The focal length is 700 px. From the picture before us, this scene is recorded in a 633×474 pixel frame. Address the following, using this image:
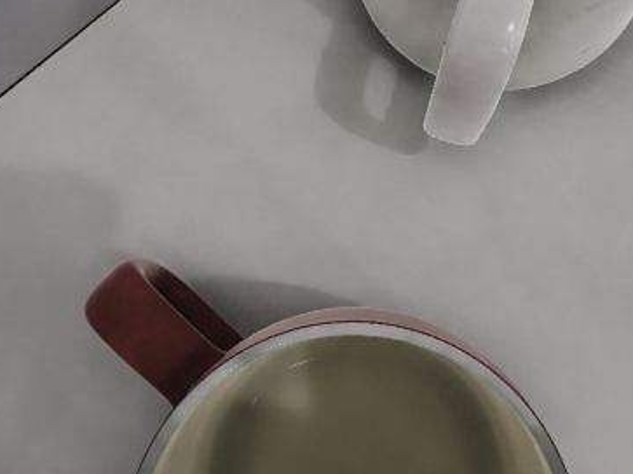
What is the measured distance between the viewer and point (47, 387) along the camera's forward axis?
21.3cm

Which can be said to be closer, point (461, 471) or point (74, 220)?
point (461, 471)

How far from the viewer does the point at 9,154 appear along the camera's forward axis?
0.747 ft

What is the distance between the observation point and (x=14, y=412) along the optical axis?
0.212m

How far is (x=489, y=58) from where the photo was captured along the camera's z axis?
0.146 m

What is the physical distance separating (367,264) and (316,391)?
0.136ft

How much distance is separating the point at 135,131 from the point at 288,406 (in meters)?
0.099

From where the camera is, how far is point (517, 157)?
218 millimetres

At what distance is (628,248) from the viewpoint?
0.210 m

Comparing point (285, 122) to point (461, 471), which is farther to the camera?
point (285, 122)

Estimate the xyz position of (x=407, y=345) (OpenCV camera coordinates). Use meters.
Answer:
(0.026, 0.031, 0.198)

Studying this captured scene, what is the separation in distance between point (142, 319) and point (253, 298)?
0.246ft

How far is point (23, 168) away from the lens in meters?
0.226

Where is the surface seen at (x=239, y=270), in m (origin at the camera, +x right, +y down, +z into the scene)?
(-0.023, 0.011, 0.216)

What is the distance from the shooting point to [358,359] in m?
0.203

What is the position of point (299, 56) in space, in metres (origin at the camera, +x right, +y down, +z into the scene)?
(-0.005, -0.058, 0.228)

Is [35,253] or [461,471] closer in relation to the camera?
[461,471]

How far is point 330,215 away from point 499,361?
6.8 centimetres

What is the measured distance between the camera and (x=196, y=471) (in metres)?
0.185

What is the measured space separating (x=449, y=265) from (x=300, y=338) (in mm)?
101

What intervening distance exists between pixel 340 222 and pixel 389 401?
0.057 meters
